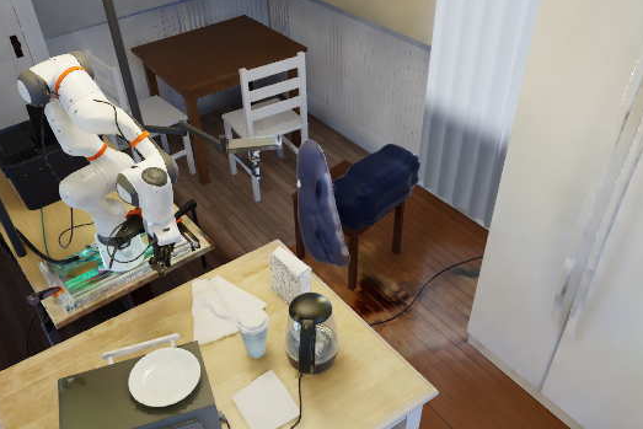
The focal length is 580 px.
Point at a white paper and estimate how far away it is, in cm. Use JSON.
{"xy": [261, 405], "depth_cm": 157.5}
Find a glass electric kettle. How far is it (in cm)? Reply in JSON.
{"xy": [305, 333], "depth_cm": 149.7}
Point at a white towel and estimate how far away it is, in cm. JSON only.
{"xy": [220, 303], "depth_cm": 186.7}
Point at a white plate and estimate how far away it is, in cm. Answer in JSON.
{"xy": [156, 373], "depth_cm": 142.8}
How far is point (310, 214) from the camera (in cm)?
245.4
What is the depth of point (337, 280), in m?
3.184
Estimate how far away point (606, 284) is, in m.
1.968
